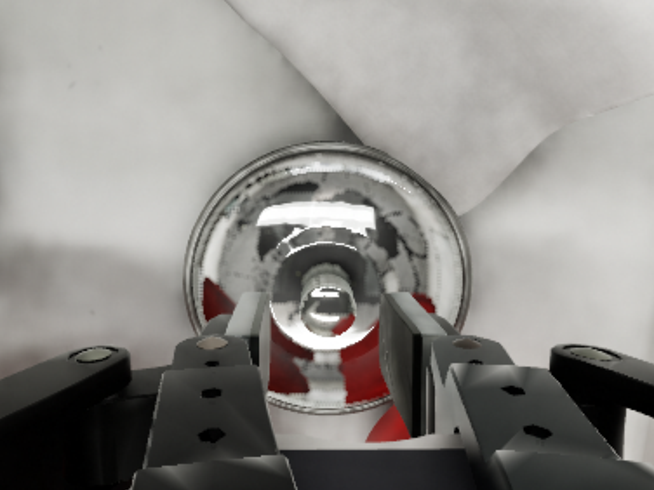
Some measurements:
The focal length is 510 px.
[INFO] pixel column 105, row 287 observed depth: 17.0 cm
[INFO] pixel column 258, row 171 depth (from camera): 15.8 cm
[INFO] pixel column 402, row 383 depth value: 10.6 cm
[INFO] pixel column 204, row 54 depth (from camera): 15.7 cm
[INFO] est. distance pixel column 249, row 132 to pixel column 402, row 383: 9.4 cm
